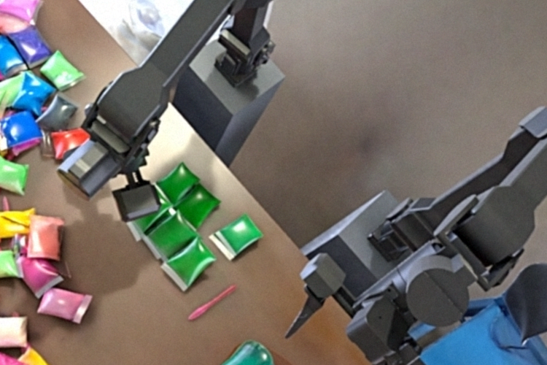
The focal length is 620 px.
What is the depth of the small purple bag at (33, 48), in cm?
112.6
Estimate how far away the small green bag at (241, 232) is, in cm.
109.8
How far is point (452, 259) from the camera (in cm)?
62.1
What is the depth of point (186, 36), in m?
0.730
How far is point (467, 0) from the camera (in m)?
2.172
